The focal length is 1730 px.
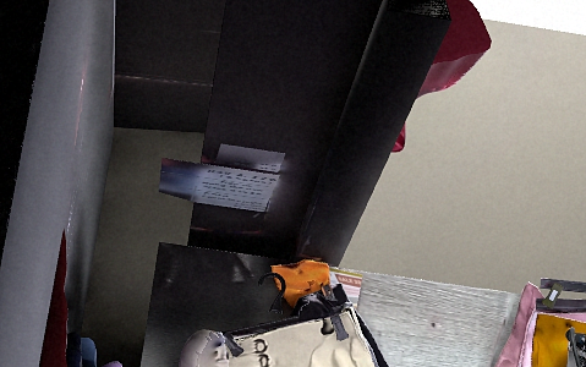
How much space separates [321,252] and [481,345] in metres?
0.43

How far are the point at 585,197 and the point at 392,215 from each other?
0.61m

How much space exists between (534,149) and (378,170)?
6.810 ft

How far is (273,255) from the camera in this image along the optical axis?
4.12 m

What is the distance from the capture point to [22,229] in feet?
8.92

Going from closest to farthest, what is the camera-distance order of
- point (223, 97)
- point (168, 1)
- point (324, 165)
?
point (223, 97) < point (324, 165) < point (168, 1)

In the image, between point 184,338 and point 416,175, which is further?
point 416,175

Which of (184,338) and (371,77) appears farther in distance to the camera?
(184,338)

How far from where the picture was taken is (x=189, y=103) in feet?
16.40

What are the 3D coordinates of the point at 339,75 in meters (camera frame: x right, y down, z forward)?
(0.082, -0.192, 3.065)

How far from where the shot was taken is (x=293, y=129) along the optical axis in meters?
3.34

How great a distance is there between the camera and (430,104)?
209.97 inches

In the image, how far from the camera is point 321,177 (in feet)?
11.50

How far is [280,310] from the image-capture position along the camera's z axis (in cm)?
380.3

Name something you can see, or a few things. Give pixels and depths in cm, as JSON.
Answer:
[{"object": "pink garment", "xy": [510, 355], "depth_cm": 386.3}, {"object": "dark plastic hangers", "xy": [560, 284], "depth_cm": 386.5}, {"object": "black clip hanger", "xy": [293, 321], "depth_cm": 380.5}]

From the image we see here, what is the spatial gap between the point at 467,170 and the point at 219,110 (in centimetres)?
209.5

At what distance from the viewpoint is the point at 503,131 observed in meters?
5.33

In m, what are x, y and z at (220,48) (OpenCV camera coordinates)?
(-0.126, -0.235, 3.019)
